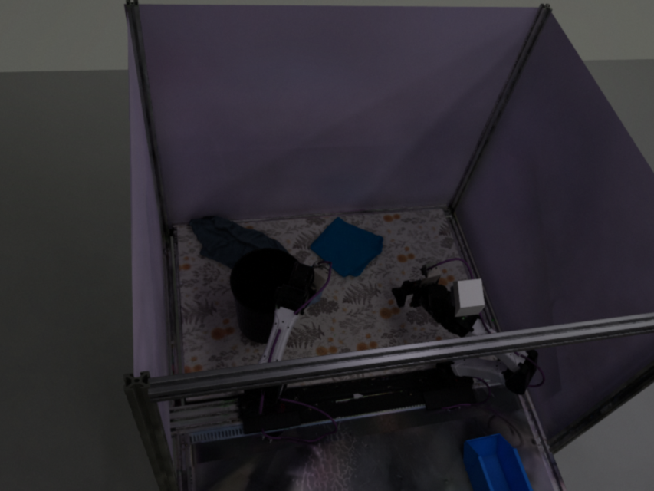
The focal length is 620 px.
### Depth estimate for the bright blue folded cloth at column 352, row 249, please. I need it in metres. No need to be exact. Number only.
2.4

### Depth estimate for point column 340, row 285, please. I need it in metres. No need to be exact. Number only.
2.3

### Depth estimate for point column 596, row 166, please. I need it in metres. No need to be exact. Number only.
1.7

